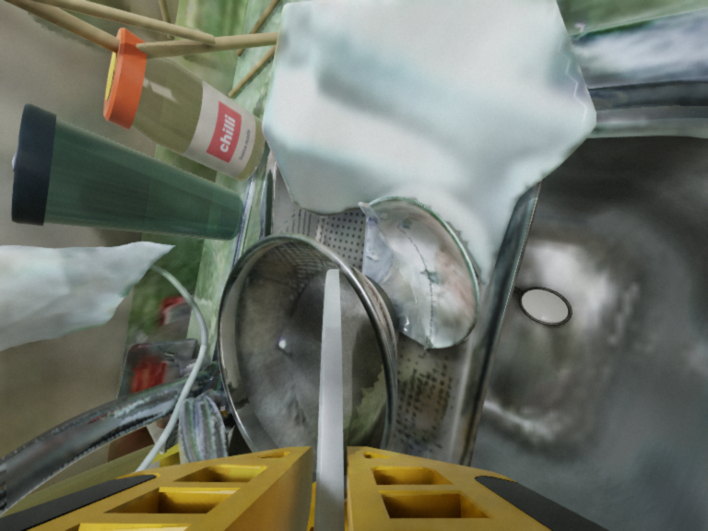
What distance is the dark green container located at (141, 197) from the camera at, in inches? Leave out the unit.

7.8

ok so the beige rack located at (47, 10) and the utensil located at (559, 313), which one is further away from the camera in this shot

utensil

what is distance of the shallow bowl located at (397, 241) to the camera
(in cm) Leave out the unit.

20.2

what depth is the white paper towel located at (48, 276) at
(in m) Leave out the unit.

0.161

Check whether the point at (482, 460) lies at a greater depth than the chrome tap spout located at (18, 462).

Yes.

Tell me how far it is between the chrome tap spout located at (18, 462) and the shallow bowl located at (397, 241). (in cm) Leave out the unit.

28.7

